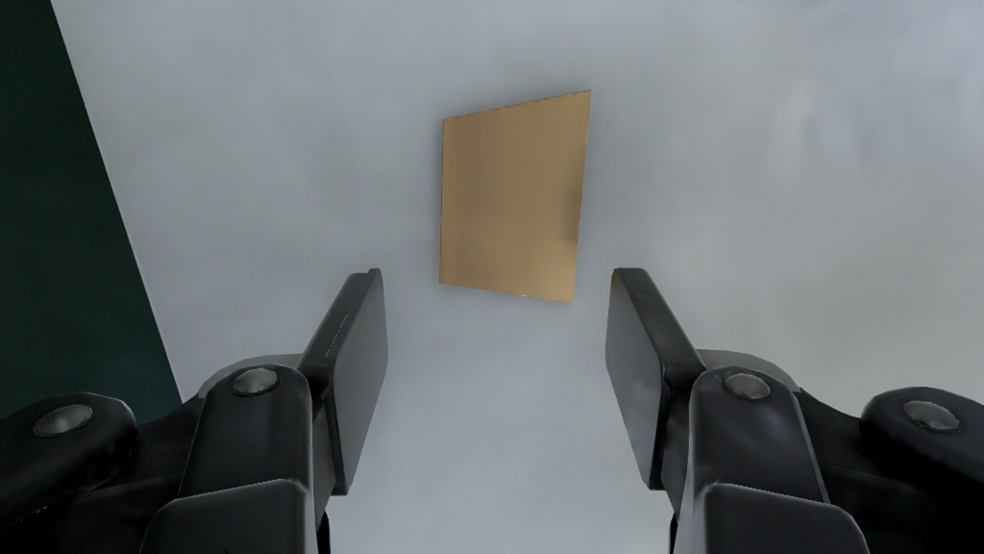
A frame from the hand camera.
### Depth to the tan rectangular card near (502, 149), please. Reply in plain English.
The estimated depth of the tan rectangular card near (502, 149) from the camera is 0.127m.

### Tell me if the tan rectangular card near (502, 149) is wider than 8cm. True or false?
False.

